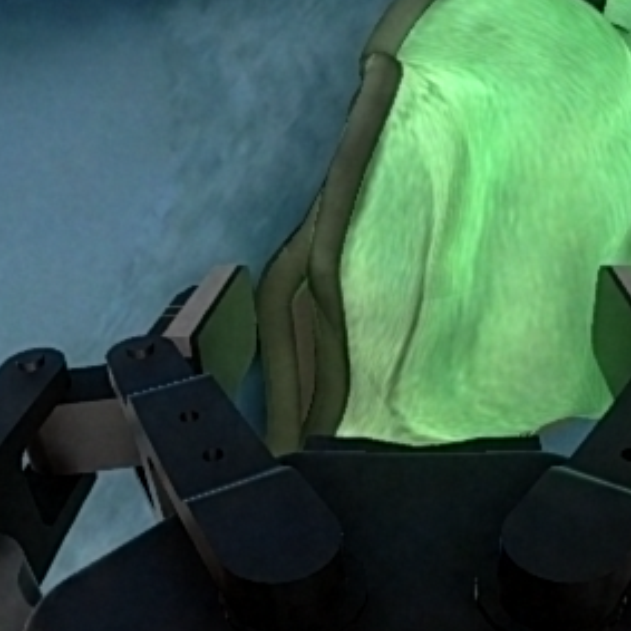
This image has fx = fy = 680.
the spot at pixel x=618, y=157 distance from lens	6.0 in
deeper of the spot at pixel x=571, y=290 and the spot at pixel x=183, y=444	the spot at pixel x=571, y=290
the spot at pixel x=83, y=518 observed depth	7.9 in
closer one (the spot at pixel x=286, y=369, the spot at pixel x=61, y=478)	the spot at pixel x=61, y=478
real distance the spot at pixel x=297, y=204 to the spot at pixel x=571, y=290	3.2 in
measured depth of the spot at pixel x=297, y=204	7.6 in
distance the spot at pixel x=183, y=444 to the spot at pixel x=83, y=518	5.6 in
